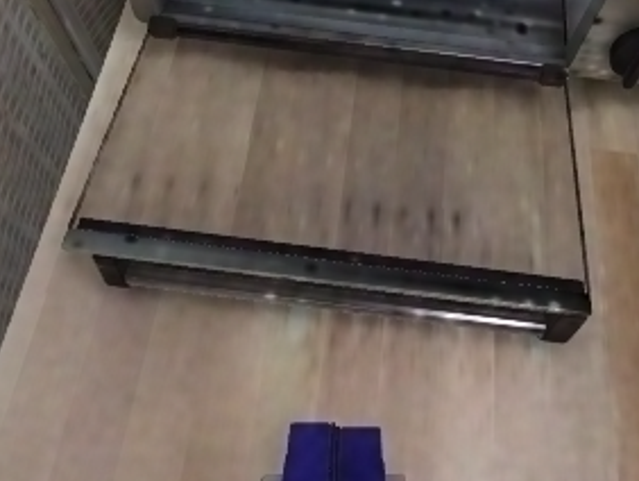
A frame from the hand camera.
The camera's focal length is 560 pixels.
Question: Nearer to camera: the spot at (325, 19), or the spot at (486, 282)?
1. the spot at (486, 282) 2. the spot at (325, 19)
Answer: 1.

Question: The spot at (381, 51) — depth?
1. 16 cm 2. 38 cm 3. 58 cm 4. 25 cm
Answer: 2.

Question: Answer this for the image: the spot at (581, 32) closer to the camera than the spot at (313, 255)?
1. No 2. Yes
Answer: 1.

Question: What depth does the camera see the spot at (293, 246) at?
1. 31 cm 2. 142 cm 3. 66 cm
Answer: 1.

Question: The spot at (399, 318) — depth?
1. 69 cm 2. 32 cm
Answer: 2.

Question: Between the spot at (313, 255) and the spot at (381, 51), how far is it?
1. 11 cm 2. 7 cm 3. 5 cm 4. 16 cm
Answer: 4.

